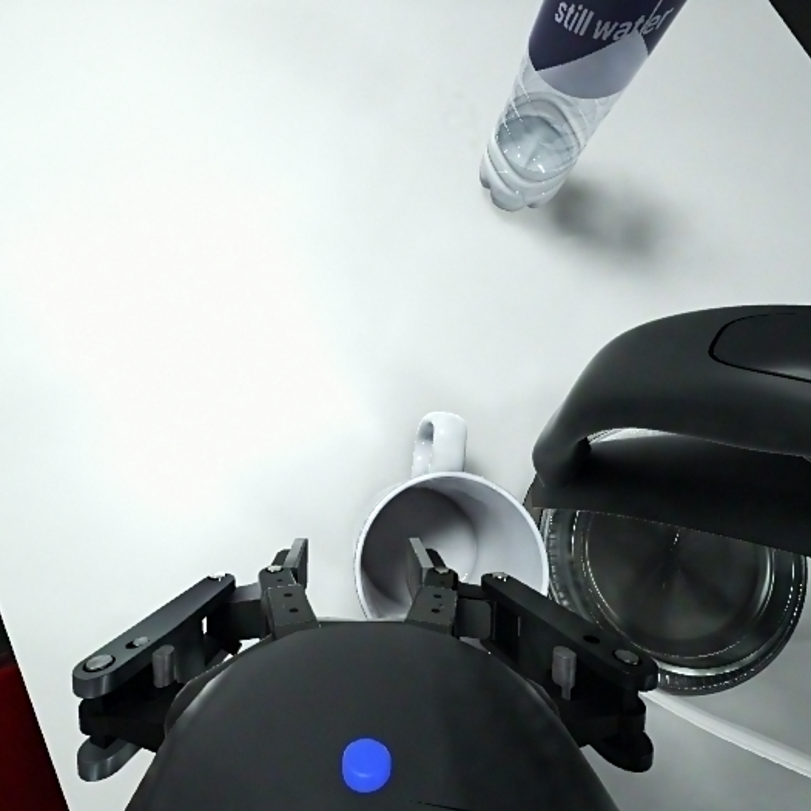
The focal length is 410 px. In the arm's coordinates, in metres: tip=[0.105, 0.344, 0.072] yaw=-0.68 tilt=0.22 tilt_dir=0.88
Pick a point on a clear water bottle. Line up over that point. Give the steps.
Clear water bottle: pixel (537, 116)
Spot straight below the gripper: (353, 540)
Error right in the picture ≈ 0.108 m
Error up in the picture ≈ 0.250 m
Picture right, in the arm's axes = (cos(yaw), sin(yaw)) = (cos(-0.68), sin(-0.68)) = (0.778, -0.629)
Picture up, in the arm's axes = (-sin(yaw), cos(yaw)) = (0.629, 0.778)
Move = error right × picture right + error up × picture up = 0.108 × (0.778, -0.629) + 0.250 × (0.629, 0.778) = (0.241, 0.127) m
New position = tip + move = (0.105, 0.344) + (0.241, 0.127) = (0.346, 0.471) m
Length of the move = √(0.241² + 0.127²) = 0.272 m
Lined up already (within 0.02 m)? 0.272 ≥ 0.02, so no
